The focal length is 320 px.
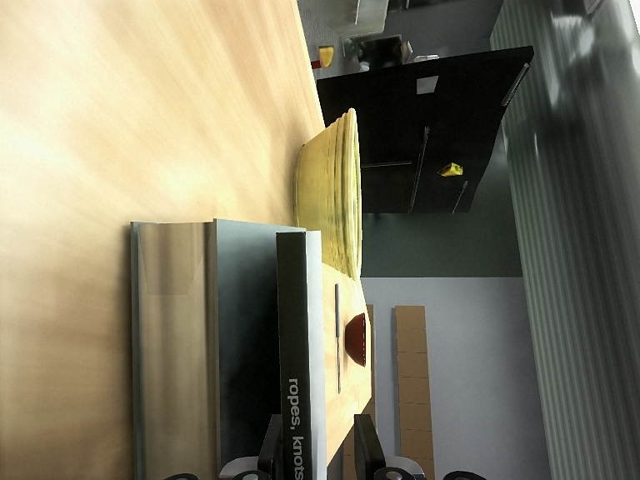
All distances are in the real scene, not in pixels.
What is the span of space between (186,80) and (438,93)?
1.487m

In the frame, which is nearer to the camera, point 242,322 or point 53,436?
point 53,436

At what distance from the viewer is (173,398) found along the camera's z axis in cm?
11.8

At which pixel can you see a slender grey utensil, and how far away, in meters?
(336,303), 0.659 meters

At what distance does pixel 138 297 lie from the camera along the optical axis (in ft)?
0.395

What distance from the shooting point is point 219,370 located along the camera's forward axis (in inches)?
4.44

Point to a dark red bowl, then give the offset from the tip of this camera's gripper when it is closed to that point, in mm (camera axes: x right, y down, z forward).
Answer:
(352,347), offset (81, 181, 655)

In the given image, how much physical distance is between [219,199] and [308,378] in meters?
0.123

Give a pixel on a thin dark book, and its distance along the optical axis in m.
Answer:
(299, 330), 0.106 m

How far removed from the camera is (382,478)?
0.094 m

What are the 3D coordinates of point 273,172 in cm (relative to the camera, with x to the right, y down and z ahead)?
(-4.2, -6.2, 29.2)

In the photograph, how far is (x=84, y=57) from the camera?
10.4 cm

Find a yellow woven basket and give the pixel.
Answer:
(336, 204)

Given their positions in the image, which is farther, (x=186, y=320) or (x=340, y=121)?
(x=340, y=121)

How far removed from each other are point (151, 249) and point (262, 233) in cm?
5.2

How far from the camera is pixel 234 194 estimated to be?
21.1 centimetres

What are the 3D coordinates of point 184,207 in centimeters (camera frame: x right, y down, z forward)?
(-6.6, -1.6, 15.6)

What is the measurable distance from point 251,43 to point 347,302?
749 millimetres

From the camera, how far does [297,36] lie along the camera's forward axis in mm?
394

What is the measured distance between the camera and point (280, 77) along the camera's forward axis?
0.320m

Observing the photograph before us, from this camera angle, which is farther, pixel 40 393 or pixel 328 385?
pixel 328 385
